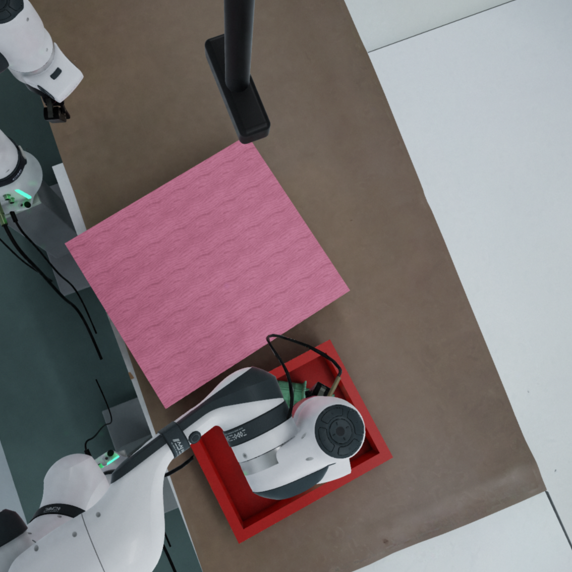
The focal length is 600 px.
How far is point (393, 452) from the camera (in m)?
1.40
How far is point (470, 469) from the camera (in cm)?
139.5
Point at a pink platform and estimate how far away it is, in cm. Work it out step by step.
Pixel: (178, 269)
Endpoints: (115, 326), (299, 213)
Size in the image = √((299 − 115)² + (326 − 213)²) = 216 px
Real size ≈ 48.2 cm
Depth = focal length × real size ÷ size in the image = 600 × 48.2 ÷ 216 = 133.9 cm
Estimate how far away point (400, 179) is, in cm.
148.6
